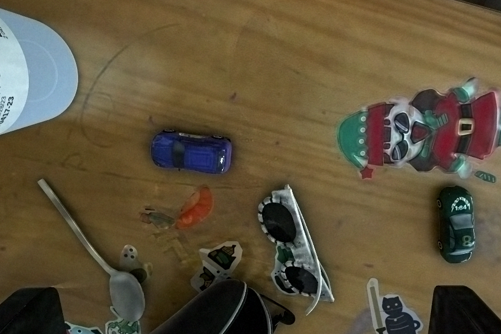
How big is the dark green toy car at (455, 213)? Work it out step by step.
True span ≈ 7.4 cm
Endpoints: (455, 185), (456, 263)
Apparent span = sqrt((456 - 455)^2 + (263 - 185)^2) = 78 px
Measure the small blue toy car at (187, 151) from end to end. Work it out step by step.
True span ≈ 6.9 cm
Endpoints: (150, 147), (230, 157)
Apparent span = sqrt((230 - 150)^2 + (157 - 147)^2) = 81 px
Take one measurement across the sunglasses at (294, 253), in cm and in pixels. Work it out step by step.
True span ≈ 10.0 cm
Endpoints: (271, 197), (316, 304)
Apparent span = sqrt((316 - 271)^2 + (304 - 197)^2) = 116 px
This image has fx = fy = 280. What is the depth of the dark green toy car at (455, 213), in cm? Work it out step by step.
Depth = focal length * true span / apparent span = 280 * 7.4 / 78 = 26.6 cm
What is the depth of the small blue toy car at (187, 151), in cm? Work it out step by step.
Depth = focal length * true span / apparent span = 280 * 6.9 / 81 = 23.9 cm
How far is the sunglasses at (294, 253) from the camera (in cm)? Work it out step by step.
Depth = focal length * true span / apparent span = 280 * 10.0 / 116 = 24.1 cm
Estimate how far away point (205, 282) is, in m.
0.279
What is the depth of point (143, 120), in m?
0.246
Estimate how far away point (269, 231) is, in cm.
25.6
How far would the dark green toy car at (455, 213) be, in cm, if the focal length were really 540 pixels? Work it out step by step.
Depth = focal length * true span / apparent span = 540 * 7.4 / 78 = 51.2 cm
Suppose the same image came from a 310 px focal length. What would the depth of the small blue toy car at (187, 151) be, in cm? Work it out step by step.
Depth = focal length * true span / apparent span = 310 * 6.9 / 81 = 26.4 cm
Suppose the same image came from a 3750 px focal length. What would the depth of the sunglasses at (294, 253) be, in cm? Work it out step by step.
Depth = focal length * true span / apparent span = 3750 * 10.0 / 116 = 323.3 cm
